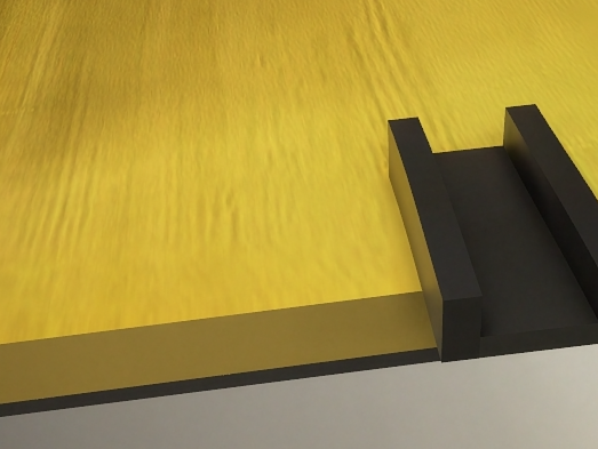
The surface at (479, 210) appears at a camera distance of 12 inches.
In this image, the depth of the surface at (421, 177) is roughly 12 inches.
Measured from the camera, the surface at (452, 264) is 11 inches away.
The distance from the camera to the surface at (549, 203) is 12 inches.
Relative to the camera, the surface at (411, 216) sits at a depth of 12 inches.
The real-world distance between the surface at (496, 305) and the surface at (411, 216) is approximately 2 inches.
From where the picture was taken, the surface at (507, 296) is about 11 inches away.
